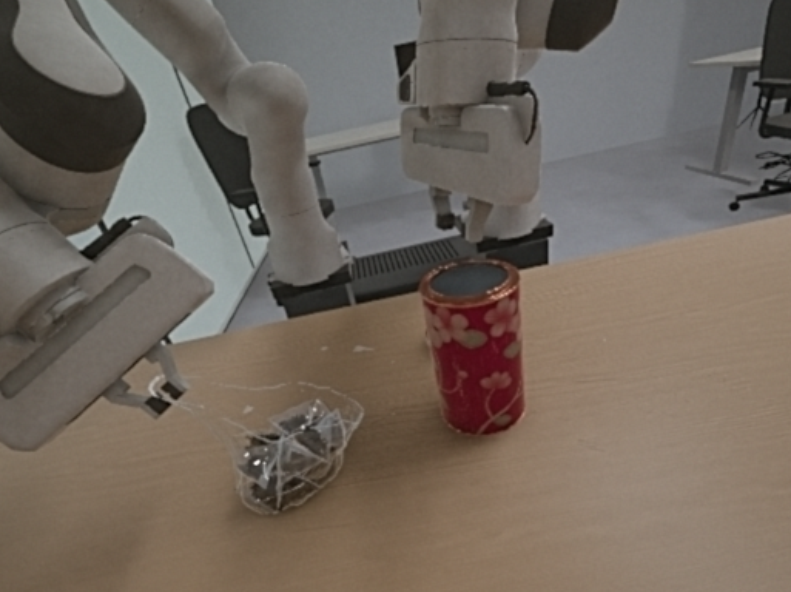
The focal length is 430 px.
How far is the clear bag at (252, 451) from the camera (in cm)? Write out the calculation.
Real span: about 12.0 cm
Edge pixels: (250, 508), (256, 388)
Span in pixels = sqrt((256 - 250)^2 + (508 - 388)^2) = 120 px
Depth = focal length * real span / span in pixels = 430 * 12.0 / 120 = 43.0 cm
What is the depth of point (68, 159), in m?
0.327
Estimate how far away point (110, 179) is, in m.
0.374
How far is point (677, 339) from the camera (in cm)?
57.2
